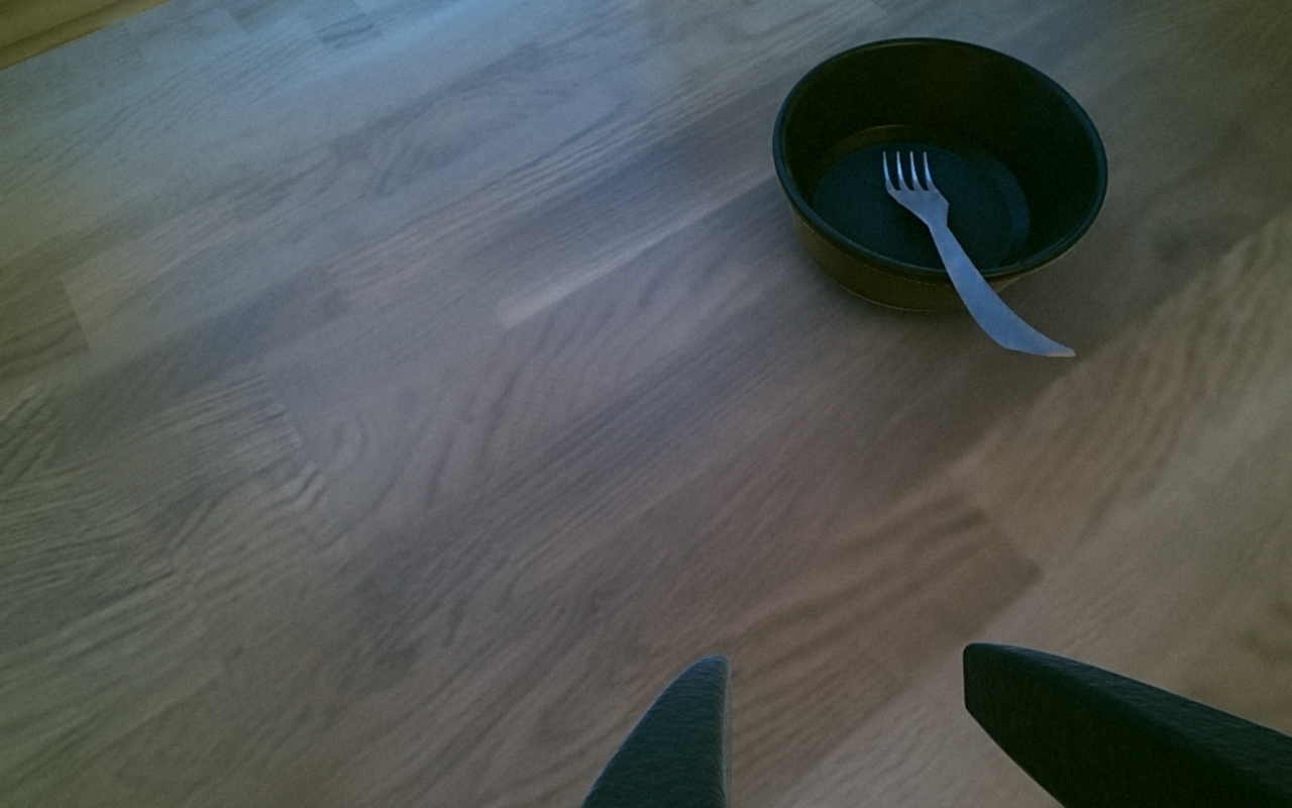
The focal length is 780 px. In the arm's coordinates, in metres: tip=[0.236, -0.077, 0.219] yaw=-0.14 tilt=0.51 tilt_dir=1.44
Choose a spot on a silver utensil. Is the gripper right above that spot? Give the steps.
Silver utensil: pixel (963, 281)
Going straight down, the gripper lands at: (773, 739)
Gap right in the picture ≈ 0.076 m
Gap up in the picture ≈ 0.137 m
Picture right, in the arm's axes = (cos(yaw), sin(yaw)) = (cos(-0.14), sin(-0.14)) = (0.990, -0.140)
Picture up, in the arm's axes = (-sin(yaw), cos(yaw)) = (0.140, 0.990)
Move = gap right × picture right + gap up × picture up = 0.076 × (0.990, -0.140) + 0.137 × (0.140, 0.990) = (0.094, 0.125) m
Target = tip + move = (0.236, -0.077) + (0.094, 0.125) = (0.330, 0.048) m
Distance to move = √(0.094² + 0.125²) = 0.156 m
Lined up (within 0.02 m)? 0.156 ≥ 0.02, so no
